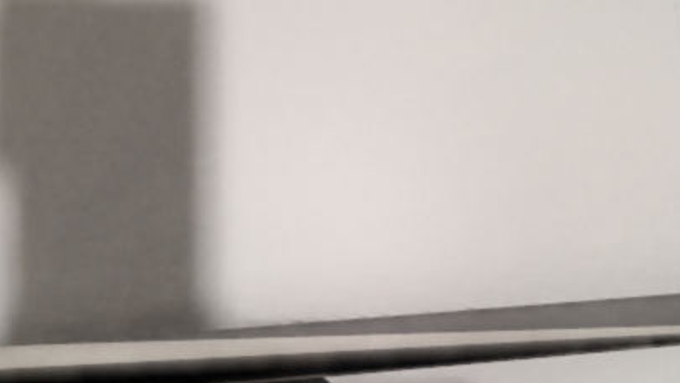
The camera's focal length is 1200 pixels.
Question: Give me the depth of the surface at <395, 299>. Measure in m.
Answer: 0.163 meters

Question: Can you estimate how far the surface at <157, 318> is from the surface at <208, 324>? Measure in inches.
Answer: 0.3 inches

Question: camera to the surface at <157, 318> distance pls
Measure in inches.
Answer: 6.1 inches

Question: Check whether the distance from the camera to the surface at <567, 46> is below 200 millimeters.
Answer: yes

